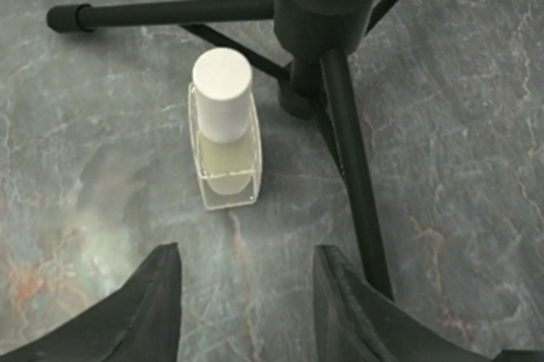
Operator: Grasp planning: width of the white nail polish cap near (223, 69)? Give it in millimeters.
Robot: 15mm.
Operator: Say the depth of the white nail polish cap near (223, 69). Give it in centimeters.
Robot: 14.2cm.
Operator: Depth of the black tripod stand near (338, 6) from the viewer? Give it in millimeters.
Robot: 142mm.
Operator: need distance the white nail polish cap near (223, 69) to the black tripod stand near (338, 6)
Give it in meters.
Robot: 0.034m.
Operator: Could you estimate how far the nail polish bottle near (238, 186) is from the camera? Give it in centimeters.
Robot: 17.5cm.
